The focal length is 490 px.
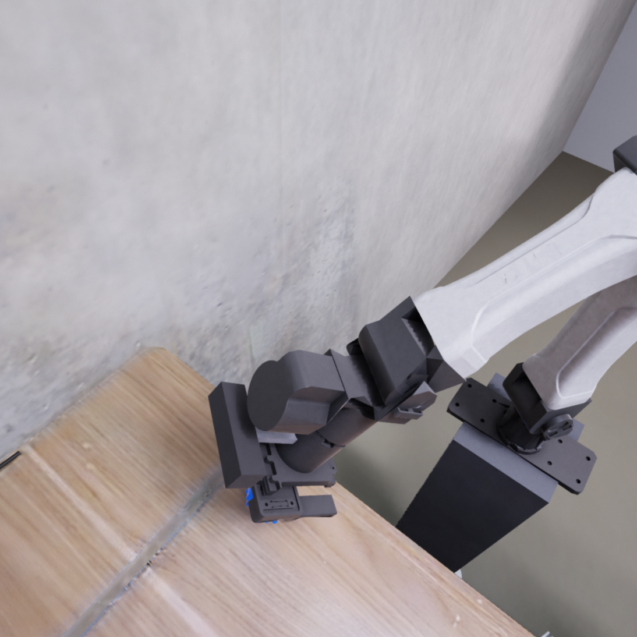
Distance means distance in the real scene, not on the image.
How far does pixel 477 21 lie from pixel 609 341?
86.3cm

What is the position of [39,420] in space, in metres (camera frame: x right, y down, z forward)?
(-0.364, 0.133, 0.647)

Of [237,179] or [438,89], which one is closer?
[237,179]

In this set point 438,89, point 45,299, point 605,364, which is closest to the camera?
point 605,364

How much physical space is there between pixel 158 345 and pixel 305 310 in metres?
0.431

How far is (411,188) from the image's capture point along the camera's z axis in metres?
1.250

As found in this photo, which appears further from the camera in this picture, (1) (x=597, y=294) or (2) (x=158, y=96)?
(2) (x=158, y=96)

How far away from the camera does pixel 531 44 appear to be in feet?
4.534

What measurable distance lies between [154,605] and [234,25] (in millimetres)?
647

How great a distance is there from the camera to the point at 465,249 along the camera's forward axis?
212.8 centimetres

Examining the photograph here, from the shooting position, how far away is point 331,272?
3.729 ft

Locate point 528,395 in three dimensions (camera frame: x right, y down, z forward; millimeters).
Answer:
(246, 90, 574)

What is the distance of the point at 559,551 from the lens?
1419mm

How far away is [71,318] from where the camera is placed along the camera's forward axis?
599 mm

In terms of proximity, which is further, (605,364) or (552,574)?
(552,574)

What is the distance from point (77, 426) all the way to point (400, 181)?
865 millimetres

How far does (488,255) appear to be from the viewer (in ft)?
7.143

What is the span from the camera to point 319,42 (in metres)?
0.688

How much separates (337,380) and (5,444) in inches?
18.85

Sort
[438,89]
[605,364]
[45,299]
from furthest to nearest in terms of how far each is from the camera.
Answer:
[438,89], [45,299], [605,364]

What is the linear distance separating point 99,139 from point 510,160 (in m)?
1.766

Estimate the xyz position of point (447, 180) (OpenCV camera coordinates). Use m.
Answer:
(0.375, -0.399, 1.440)

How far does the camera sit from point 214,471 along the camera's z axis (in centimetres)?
63.0
